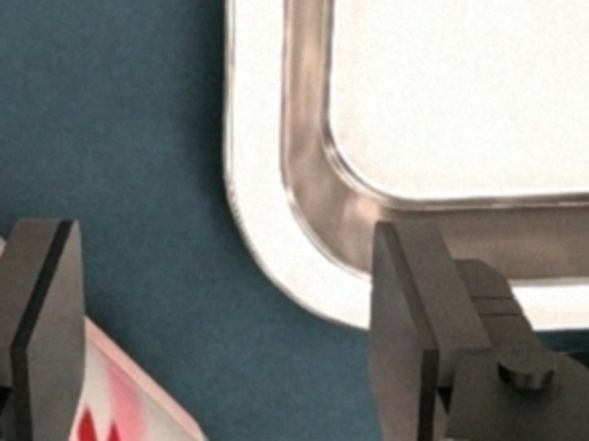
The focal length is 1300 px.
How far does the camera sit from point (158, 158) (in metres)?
0.248

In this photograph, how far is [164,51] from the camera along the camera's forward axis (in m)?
0.241

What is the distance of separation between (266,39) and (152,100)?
3.1 centimetres

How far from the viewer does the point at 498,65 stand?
0.252 metres

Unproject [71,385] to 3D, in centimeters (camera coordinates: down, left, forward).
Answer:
(1.9, 2.6, 14.8)

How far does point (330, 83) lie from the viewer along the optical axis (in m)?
0.247

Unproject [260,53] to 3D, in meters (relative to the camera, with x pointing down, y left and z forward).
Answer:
(-0.029, 0.006, 0.223)

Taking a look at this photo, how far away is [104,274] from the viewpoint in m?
0.255

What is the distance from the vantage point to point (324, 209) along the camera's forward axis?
24.5 cm

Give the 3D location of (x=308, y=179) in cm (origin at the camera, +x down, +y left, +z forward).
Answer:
(-0.8, -0.3, 24.2)

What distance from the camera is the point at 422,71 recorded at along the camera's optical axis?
25.0 cm

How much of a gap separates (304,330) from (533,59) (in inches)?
2.79

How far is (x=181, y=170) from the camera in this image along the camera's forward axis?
0.250 m

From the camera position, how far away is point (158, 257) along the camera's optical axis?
0.838ft
